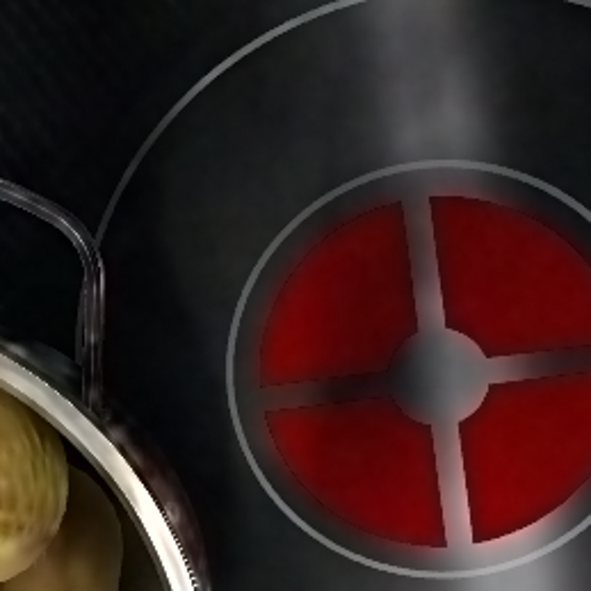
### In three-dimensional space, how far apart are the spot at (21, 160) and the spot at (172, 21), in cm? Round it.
~3 cm

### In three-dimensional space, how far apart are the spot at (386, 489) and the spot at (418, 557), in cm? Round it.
~1 cm

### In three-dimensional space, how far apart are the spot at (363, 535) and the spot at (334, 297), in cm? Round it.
~4 cm

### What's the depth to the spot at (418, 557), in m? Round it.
~0.19 m

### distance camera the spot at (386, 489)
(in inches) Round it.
~8 in

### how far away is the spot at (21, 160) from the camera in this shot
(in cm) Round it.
~19 cm

